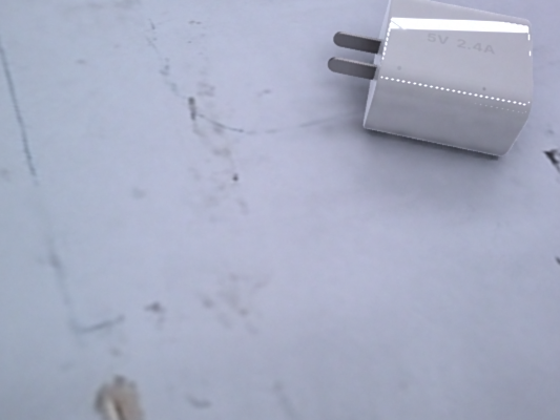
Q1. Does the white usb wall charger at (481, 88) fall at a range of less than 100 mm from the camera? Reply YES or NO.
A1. NO.

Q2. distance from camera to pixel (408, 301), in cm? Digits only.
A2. 19.8

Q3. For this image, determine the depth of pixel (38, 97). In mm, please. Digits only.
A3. 230

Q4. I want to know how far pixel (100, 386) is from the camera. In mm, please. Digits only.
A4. 175

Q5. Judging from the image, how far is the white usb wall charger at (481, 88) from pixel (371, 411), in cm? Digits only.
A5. 10.6

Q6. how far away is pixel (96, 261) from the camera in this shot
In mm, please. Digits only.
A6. 195

